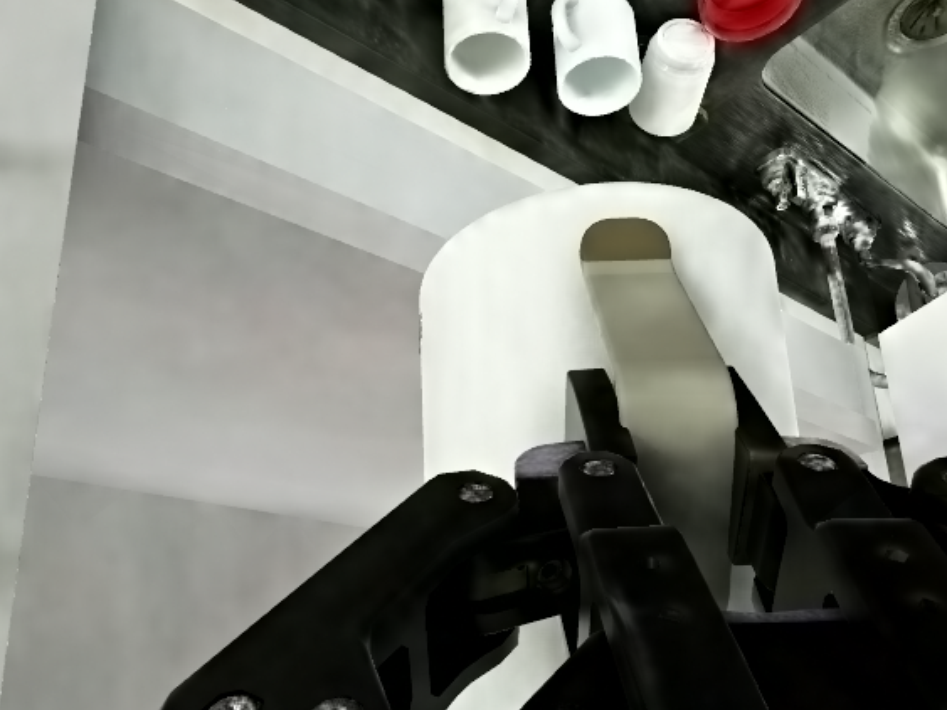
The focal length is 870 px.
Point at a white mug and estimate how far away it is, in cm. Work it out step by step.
Location: (609, 26)
Opposite edges: (555, 54), (637, 45)
Span in pixels = √((637 − 555)² + (54 − 45)²) = 82 px
Physical span ≈ 7.6 cm
Depth = focal length × physical span / span in pixels = 870 × 7.6 / 82 = 80.6 cm
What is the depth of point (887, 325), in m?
1.330
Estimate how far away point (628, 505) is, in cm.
11.6
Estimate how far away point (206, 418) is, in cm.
41.9
